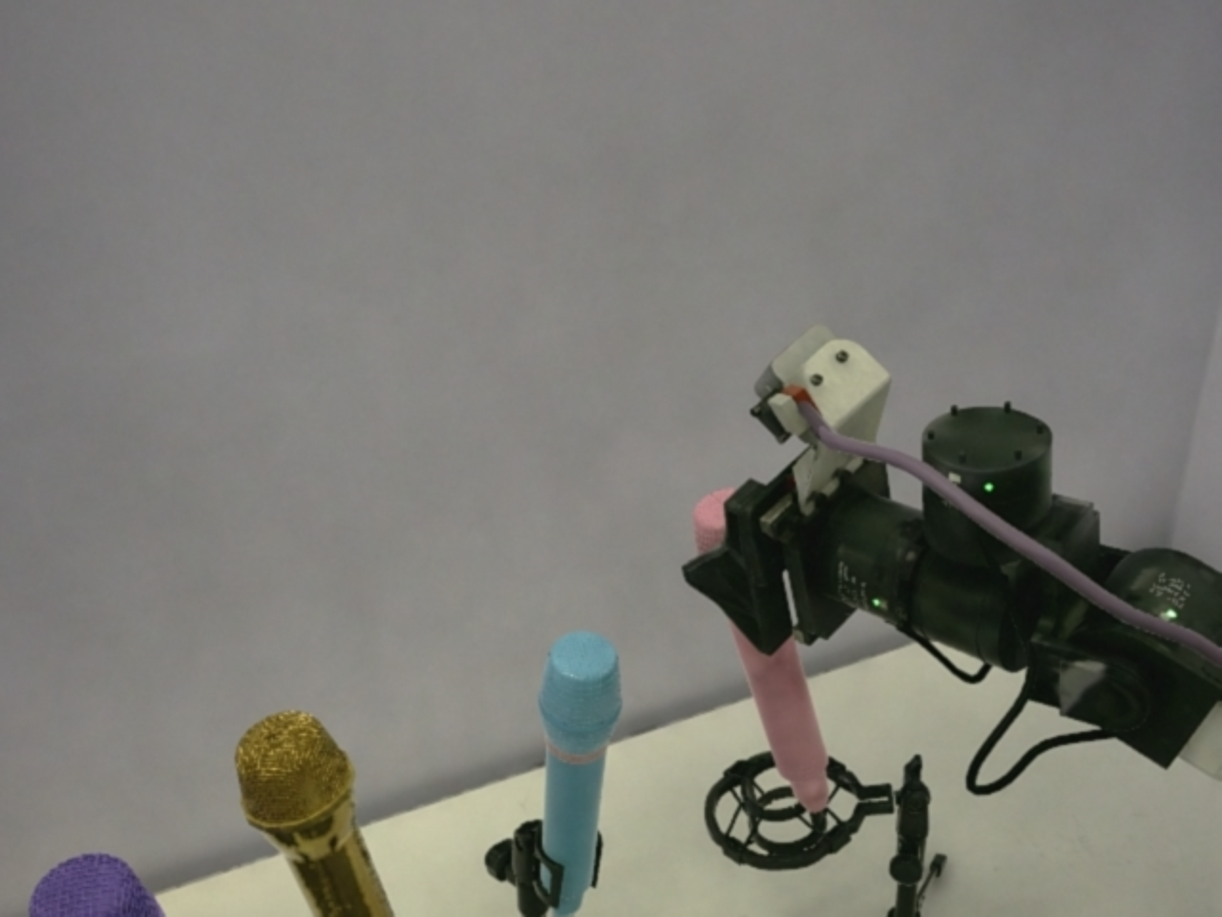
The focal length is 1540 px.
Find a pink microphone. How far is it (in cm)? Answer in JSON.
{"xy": [791, 696], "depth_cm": 89.3}
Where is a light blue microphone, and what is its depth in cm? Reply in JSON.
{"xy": [575, 759], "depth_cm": 84.4}
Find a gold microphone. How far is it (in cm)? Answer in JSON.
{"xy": [323, 853], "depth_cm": 67.2}
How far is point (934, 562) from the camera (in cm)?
71.8
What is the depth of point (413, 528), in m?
1.096
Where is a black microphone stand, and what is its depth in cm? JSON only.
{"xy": [917, 816], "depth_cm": 97.5}
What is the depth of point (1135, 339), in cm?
128.7
